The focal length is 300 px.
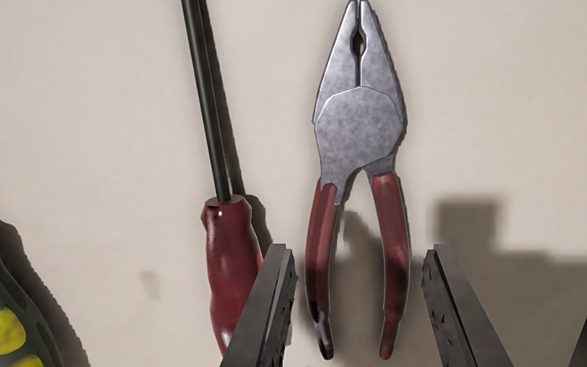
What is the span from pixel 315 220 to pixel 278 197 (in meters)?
0.023

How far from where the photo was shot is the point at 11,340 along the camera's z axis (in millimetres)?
180

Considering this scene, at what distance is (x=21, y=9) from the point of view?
143 millimetres

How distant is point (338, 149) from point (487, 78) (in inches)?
2.71

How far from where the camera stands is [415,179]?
0.135 metres

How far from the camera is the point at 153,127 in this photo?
5.92 inches

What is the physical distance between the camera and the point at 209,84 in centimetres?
13.1

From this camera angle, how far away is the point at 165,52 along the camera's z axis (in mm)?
138

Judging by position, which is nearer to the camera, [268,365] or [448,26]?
[268,365]

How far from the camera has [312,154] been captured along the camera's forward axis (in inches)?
5.53

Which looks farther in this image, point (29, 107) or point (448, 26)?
point (29, 107)

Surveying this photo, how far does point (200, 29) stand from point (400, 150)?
0.093m

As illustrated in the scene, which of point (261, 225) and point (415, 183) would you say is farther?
point (261, 225)

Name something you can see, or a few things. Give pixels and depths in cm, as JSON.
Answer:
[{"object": "red-handled screwdriver", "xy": [230, 232], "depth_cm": 13.8}, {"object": "red-handled pliers", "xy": [350, 140], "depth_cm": 12.4}]

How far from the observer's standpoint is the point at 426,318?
6.36 inches

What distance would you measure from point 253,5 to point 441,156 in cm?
9.9

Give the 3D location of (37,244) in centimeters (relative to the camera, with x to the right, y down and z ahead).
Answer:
(-12.9, 3.4, 18.6)

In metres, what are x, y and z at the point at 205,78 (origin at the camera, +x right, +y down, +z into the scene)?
(-0.031, -0.040, 0.129)
